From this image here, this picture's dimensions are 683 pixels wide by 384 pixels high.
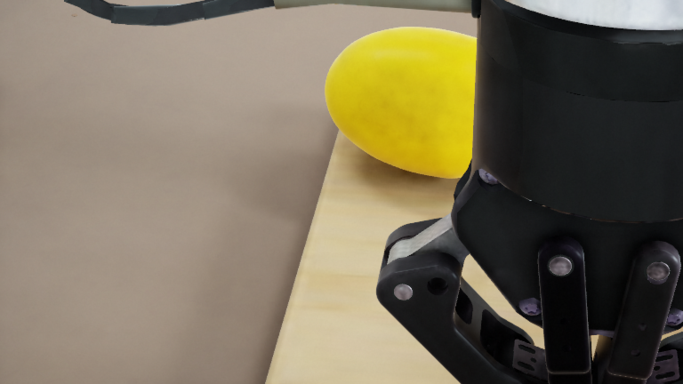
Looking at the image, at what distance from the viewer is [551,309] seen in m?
0.359

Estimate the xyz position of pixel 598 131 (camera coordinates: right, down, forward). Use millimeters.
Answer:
(59, -14, 308)

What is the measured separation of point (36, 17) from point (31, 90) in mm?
91

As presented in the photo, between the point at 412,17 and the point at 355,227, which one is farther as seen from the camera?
the point at 412,17

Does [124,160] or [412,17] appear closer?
[124,160]

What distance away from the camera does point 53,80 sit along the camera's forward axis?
689mm

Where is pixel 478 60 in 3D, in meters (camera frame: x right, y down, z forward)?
(0.034, -0.033, 0.333)

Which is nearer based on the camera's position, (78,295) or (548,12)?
(548,12)

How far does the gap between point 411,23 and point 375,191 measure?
199 millimetres

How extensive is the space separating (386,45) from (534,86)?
0.246 m

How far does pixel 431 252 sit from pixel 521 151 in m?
0.056

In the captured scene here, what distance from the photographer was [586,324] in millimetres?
361

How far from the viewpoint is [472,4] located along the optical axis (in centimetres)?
33.2

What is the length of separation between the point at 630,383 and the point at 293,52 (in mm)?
378

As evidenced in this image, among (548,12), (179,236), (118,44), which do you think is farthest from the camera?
(118,44)

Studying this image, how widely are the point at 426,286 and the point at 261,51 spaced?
14.53 inches

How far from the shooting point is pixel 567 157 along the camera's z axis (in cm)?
31.5

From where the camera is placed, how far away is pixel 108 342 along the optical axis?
50.3 cm

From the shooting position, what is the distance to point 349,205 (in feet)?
1.833

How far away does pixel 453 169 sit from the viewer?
1.811 ft

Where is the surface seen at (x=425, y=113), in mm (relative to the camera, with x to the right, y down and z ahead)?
(34, -32, 539)

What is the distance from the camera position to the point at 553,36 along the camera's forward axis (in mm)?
302

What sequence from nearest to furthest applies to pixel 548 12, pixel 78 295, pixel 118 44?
pixel 548 12 < pixel 78 295 < pixel 118 44
